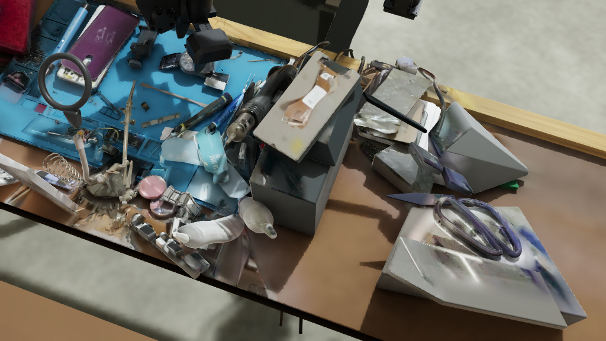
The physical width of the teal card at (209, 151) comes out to 39 millimeters.
